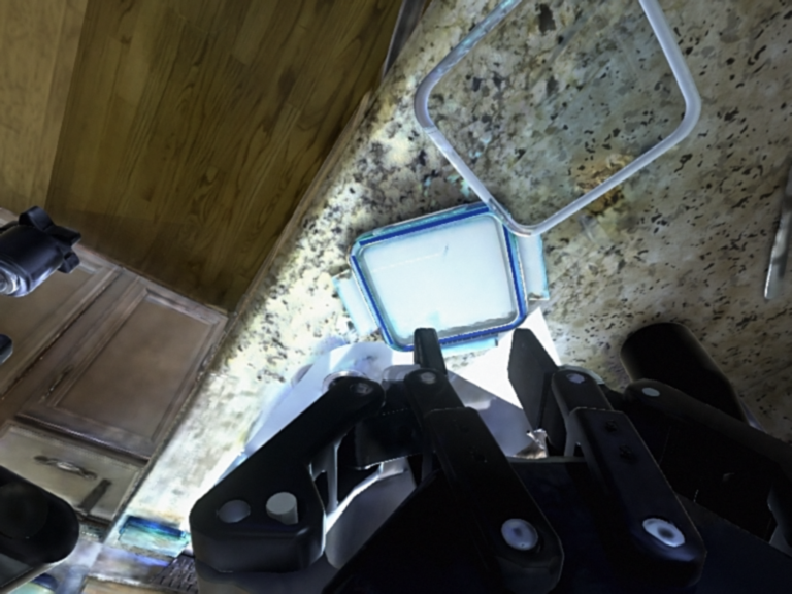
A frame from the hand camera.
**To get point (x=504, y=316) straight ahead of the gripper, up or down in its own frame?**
down

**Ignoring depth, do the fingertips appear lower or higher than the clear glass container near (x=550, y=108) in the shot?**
lower

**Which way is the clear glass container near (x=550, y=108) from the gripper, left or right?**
right

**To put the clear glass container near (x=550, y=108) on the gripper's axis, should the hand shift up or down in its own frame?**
up

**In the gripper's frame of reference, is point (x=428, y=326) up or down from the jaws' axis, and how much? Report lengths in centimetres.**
13.2 centimetres down

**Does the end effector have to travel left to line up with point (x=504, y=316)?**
no

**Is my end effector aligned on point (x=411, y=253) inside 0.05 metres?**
yes

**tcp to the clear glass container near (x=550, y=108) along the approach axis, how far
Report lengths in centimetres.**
25.4 centimetres

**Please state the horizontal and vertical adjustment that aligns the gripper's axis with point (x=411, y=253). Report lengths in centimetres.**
1.0 centimetres left, 3.4 centimetres down

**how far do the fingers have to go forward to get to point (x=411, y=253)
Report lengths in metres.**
0.304 metres

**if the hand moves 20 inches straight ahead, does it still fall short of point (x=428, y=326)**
no

